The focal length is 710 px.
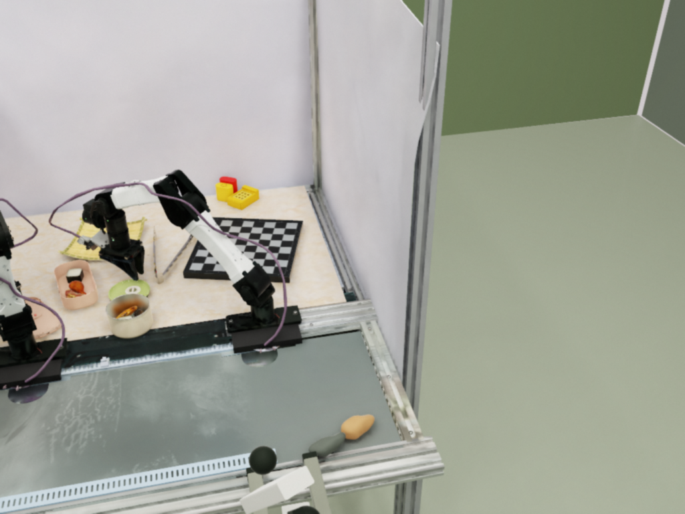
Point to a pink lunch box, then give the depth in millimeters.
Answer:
[87,301], 1984 millimeters

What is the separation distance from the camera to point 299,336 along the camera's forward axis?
187.0 centimetres

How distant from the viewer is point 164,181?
178.8 centimetres

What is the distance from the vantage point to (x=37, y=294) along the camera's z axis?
6.728ft

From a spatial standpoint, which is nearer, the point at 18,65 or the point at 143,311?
the point at 143,311

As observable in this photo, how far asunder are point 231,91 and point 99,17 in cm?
46.3

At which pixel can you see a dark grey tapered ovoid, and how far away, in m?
[324,445], 1.545 m

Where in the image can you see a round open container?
(122, 304)

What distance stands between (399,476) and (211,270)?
2.927 ft

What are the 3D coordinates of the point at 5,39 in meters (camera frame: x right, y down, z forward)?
(-1.012, -0.652, 2.129)

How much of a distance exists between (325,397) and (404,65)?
793 millimetres

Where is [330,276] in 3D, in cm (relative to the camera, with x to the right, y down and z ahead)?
(-3.7, 5.7, 212.0)

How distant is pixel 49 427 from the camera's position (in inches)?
64.38

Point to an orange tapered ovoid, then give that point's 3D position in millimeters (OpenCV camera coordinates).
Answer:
(354, 427), at (26, 379, 1579)

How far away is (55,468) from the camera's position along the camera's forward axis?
154.1 centimetres

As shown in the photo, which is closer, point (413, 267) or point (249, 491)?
point (249, 491)

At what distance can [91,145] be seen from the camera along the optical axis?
236.8 cm

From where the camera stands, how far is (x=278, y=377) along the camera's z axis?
1769 millimetres

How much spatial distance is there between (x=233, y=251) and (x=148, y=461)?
0.56 metres

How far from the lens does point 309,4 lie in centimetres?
224.4
